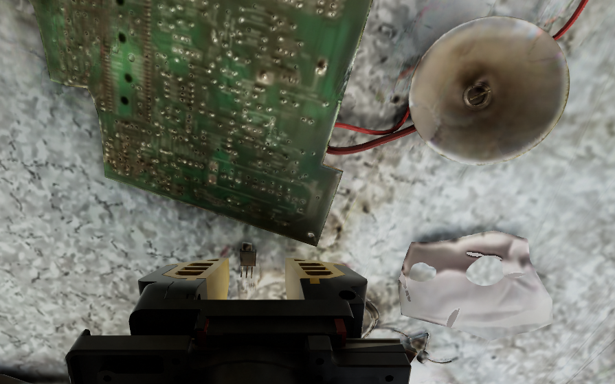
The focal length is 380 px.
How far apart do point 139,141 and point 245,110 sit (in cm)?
5.6

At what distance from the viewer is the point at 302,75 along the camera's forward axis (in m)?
0.143

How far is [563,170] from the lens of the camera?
0.216 m

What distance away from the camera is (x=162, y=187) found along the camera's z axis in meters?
0.183

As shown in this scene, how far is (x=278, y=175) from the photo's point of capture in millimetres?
168

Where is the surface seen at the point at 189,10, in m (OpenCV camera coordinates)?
(-0.044, -0.066, 0.137)

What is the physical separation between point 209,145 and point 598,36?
18.5 centimetres

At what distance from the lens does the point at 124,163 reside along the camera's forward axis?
0.589ft

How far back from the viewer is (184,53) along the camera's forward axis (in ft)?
0.479

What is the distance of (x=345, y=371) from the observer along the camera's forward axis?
4.27 inches

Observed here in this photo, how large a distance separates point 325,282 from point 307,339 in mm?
36

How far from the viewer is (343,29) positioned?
0.133 m

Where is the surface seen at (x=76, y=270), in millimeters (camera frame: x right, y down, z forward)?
(-131, 44, 204)

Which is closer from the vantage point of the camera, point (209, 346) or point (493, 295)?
point (209, 346)

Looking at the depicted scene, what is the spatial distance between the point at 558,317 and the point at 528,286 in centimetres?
3.6

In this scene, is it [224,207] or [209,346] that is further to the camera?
[224,207]

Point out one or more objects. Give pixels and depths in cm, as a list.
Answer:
- grey-brown round cup (456,97): 18.1 cm
- dark red wire (347,152): 18.6 cm
- crumpled scrap (520,295): 23.7 cm
